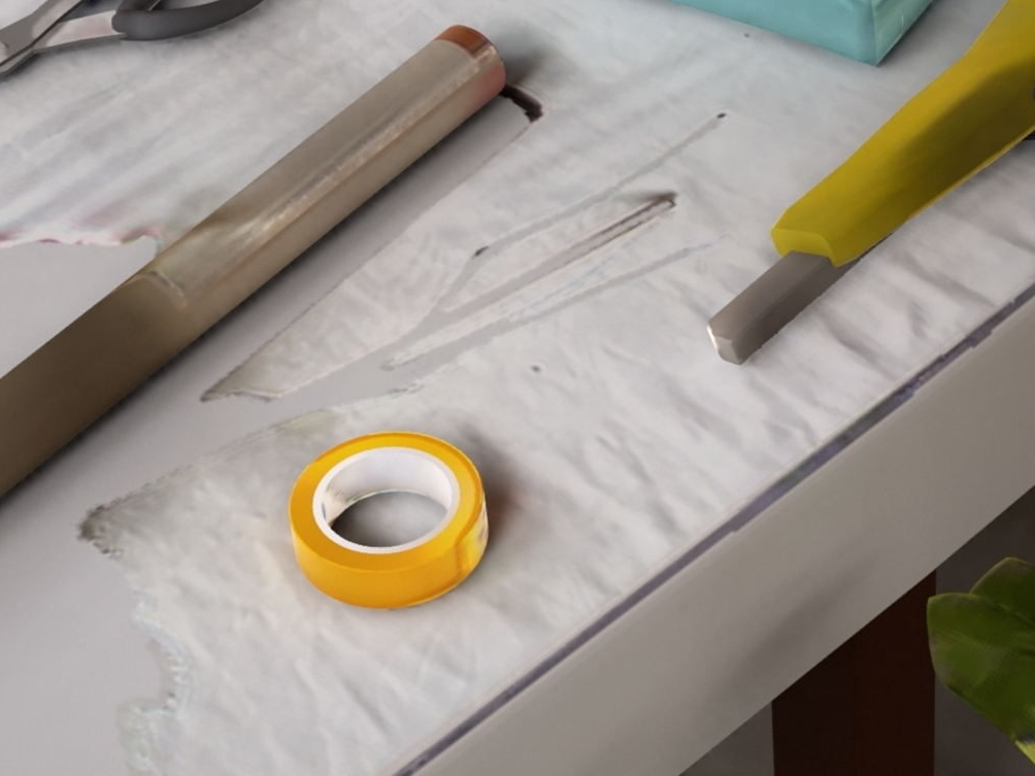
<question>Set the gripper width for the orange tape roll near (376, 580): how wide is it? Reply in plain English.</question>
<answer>Something like 4.7 centimeters.</answer>
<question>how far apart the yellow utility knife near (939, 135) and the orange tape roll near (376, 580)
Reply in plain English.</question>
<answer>About 20.5 centimeters apart.</answer>
